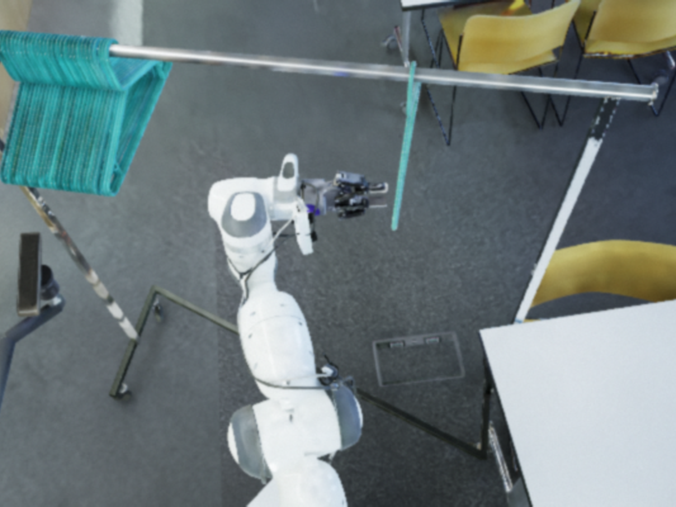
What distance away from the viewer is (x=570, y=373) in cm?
172.2

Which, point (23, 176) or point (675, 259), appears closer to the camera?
point (23, 176)

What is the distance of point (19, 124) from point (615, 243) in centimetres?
165.2

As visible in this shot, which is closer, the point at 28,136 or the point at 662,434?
the point at 28,136

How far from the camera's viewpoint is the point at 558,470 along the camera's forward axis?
5.204 ft

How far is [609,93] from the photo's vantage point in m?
1.10

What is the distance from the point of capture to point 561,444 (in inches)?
63.83

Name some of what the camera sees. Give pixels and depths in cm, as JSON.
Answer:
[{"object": "metal clothes rack", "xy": [567, 200], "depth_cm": 134.6}, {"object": "teal hanger", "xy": [396, 213], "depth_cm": 118.9}]

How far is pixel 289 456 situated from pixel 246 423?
8.4 cm

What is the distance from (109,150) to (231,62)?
1.055ft

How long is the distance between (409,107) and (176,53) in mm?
455

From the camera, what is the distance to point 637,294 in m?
2.08

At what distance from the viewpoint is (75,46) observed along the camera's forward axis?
1224mm

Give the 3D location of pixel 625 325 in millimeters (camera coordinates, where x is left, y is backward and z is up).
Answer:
(-806, -1791, -201)

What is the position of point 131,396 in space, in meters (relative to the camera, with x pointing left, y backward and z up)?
(0.821, -2.488, -0.567)

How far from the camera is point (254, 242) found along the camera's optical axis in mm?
1179

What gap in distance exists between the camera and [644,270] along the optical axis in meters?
1.98

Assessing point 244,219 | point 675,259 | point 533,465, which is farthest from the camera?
point 675,259
